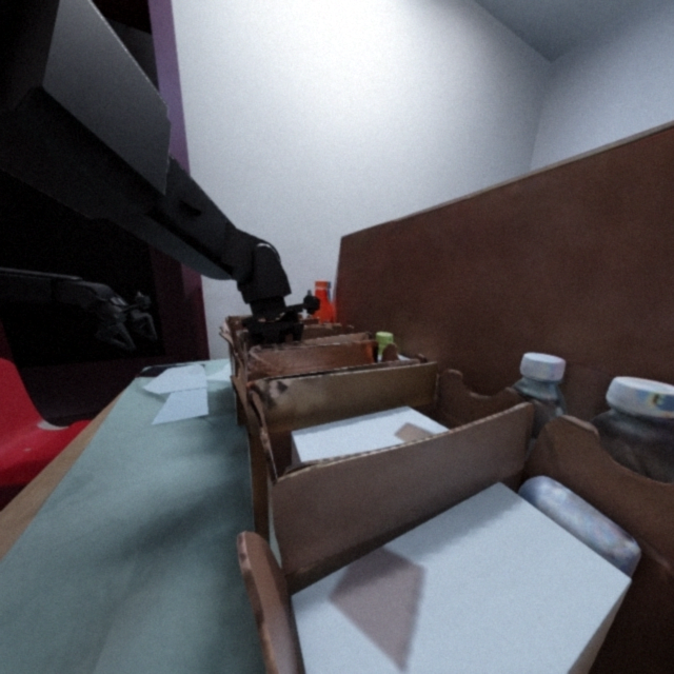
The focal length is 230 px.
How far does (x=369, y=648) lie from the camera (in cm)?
9.2

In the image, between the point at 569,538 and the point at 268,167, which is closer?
the point at 569,538

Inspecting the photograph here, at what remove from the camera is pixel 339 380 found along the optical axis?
24.0 cm

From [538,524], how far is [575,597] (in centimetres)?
3.6

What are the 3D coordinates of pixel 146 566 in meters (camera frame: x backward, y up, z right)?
(-0.237, -0.237, -0.196)

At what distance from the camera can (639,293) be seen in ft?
0.652

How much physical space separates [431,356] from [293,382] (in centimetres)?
28.0

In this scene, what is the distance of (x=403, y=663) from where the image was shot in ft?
0.292

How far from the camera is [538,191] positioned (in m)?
0.265

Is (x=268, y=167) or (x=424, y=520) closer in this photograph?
(x=424, y=520)

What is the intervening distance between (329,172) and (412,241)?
1274mm

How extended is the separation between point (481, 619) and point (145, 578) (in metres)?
0.305

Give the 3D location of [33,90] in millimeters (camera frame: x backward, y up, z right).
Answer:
(-120, 130, -160)

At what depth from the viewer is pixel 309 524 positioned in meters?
0.123

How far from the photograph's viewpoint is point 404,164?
159.9 cm

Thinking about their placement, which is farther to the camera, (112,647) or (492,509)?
(112,647)

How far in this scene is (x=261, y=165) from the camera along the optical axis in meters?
1.246

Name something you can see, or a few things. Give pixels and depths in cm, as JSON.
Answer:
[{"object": "thin flat sheets", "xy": [164, 385], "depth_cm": 57.0}]
